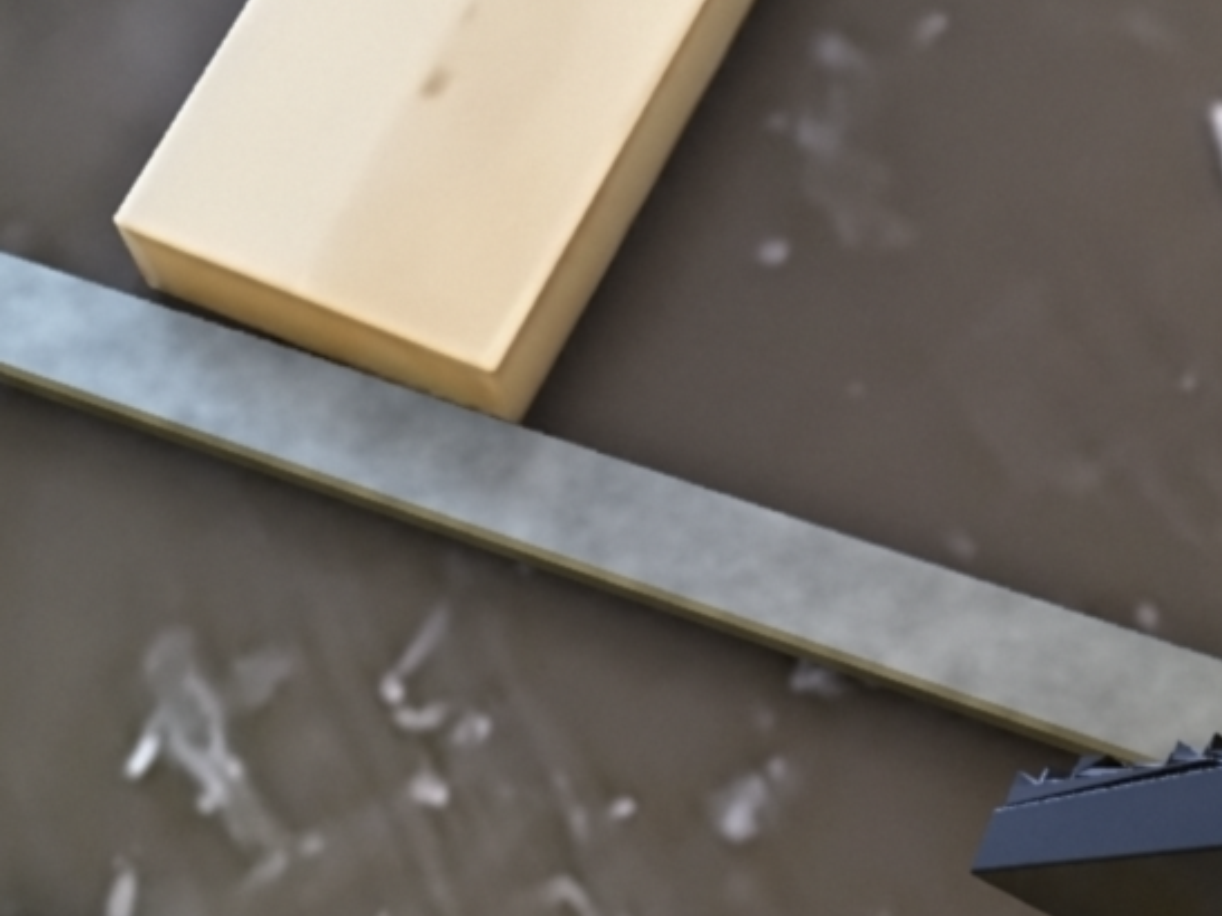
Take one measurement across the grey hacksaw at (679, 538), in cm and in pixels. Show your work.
Actual span ≈ 1.6 cm
Edge pixels: (656, 609), (698, 485)
Span in the image = √((698 − 656)² + (609 − 485)²) = 131 px
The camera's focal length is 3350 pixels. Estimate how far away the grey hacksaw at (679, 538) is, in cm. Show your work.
Distance from the camera = focal length × actual span / span in the image = 3350 × 1.6 / 131 = 40.9 cm
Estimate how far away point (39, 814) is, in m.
0.389
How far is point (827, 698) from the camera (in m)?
0.385
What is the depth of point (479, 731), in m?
0.387
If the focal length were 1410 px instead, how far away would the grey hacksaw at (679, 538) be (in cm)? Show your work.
Distance from the camera = focal length × actual span / span in the image = 1410 × 1.6 / 131 = 17.2 cm
